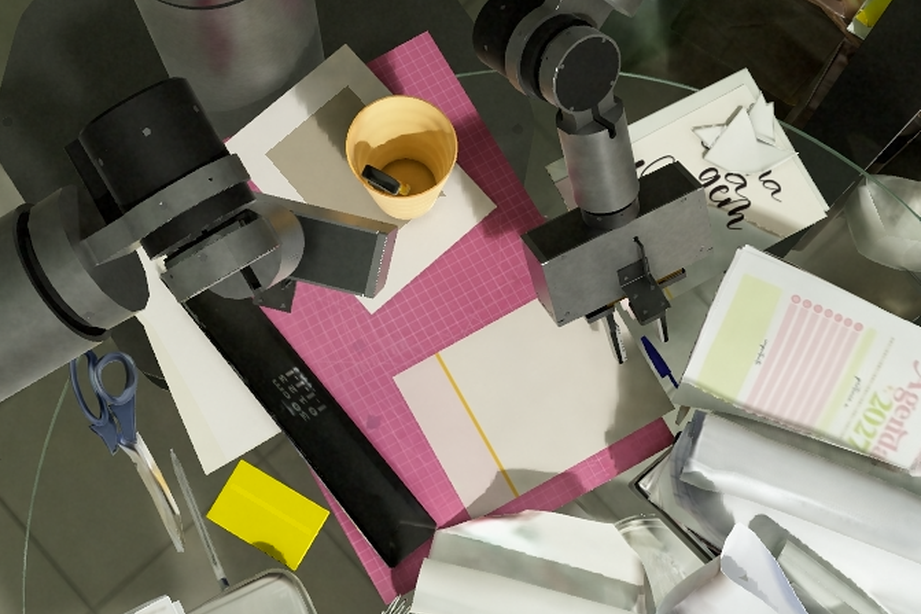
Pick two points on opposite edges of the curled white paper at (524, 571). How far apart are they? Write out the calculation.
Real span: about 20.1 cm
Opposite edges: (431, 547), (654, 604)
Span in pixels = sqrt((654 - 431)^2 + (604 - 547)^2) = 230 px
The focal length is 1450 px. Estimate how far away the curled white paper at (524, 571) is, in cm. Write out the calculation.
Distance = focal length * real span / span in pixels = 1450 * 20.1 / 230 = 126.7 cm
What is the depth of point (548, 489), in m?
1.294
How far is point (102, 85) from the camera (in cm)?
175.1
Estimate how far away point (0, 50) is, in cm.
217.4
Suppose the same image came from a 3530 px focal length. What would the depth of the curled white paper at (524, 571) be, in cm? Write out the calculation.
Distance = focal length * real span / span in pixels = 3530 * 20.1 / 230 = 308.5 cm
